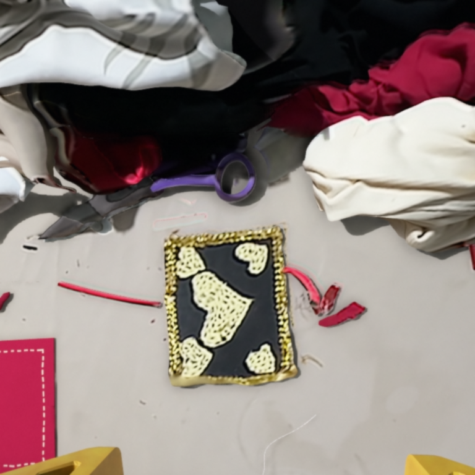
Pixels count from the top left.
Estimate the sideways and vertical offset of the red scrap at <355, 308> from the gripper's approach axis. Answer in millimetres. Right 77 mm and down 93 mm.
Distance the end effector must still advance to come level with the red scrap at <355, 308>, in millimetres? Roughly 254 mm.
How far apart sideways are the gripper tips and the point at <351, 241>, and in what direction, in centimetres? Right 7.5 cm.
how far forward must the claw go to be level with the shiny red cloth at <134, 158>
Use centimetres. Roughly 28.2 cm.
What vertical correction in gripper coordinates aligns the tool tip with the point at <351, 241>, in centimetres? Down 4.5 cm.
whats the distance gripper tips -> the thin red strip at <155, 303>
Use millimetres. Roughly 286 mm.
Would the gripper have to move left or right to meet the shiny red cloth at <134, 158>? Left.
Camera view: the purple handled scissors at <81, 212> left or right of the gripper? Left.
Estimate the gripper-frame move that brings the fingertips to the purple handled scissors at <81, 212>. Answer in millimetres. Left 152 mm, down 25 mm and forward 286 mm.
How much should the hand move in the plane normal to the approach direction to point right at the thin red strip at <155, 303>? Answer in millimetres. Left 85 mm and down 94 mm.
